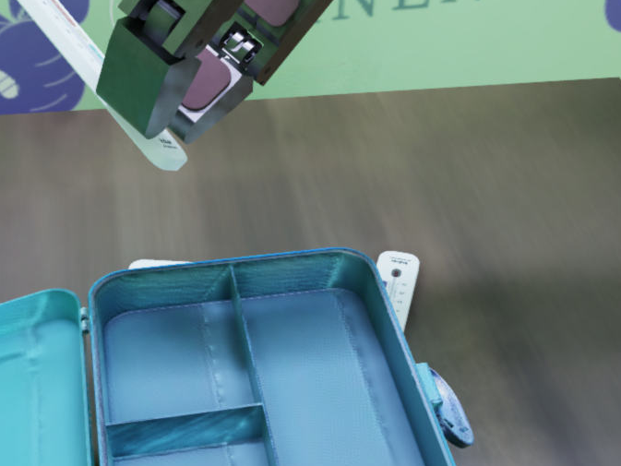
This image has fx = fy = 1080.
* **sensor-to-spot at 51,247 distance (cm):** 81.9
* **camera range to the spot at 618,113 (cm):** 99.9
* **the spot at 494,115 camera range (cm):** 98.9
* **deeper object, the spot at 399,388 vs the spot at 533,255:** spot at 533,255
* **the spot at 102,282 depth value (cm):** 59.0
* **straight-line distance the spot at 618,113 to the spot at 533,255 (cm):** 24.1
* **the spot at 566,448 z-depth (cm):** 67.6
